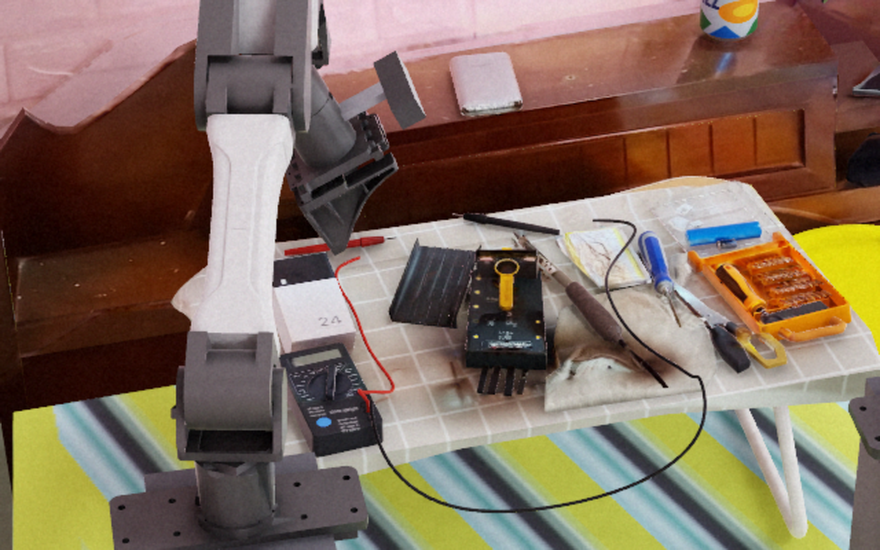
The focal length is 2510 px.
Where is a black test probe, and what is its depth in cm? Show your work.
Position in the image: (491, 220)
Edge pixels: (451, 213), (559, 234)
Size in pixels = √((559 - 451)² + (234 - 213)²) = 110 px
Actual size ≈ 11.3 cm
Distance from the camera = focal length · actual size / size in pixels = 2510 · 11.3 / 110 = 257.8 cm
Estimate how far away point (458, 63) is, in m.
2.688
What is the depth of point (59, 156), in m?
2.675
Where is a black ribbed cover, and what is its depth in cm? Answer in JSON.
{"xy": [422, 300], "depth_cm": 238.4}
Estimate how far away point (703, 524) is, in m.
2.443
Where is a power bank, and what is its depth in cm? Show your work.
Position in the image: (494, 73)
Edge pixels: (455, 87), (516, 81)
Size in pixels = √((516 - 455)² + (87 - 81)²) = 61 px
Actual size ≈ 6.5 cm
Distance from the camera = focal length · actual size / size in pixels = 2510 · 6.5 / 61 = 267.5 cm
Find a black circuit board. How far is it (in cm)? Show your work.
Position in the image: (501, 272)
Edge pixels: (467, 322), (544, 322)
Size in pixels = 544 - 467 = 77 px
Actual size ≈ 7.1 cm
Distance from the camera = focal length · actual size / size in pixels = 2510 · 7.1 / 77 = 231.4 cm
